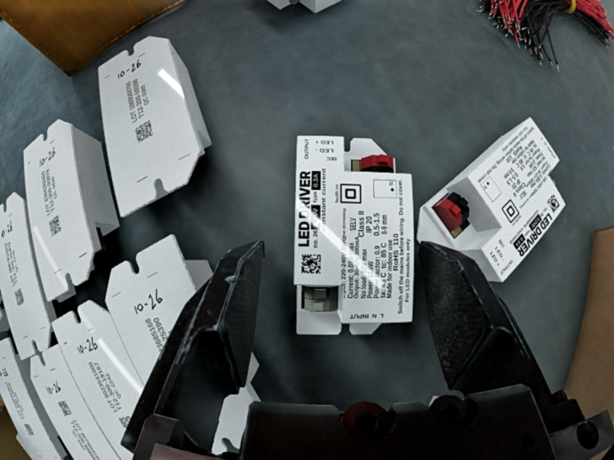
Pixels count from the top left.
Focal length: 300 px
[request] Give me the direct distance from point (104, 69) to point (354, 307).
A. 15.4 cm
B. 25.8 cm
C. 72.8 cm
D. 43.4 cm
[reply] A
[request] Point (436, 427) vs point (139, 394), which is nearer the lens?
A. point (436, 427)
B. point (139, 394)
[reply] A
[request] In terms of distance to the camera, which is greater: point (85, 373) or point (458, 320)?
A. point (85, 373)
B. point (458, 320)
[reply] A
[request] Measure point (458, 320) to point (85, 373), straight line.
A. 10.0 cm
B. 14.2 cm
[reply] B
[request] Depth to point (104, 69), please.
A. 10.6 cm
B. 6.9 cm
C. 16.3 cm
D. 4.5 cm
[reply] A
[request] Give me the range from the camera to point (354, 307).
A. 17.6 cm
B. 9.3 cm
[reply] B
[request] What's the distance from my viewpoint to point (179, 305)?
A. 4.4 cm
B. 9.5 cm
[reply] B
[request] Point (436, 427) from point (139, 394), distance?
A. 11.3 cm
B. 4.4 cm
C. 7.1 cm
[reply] A
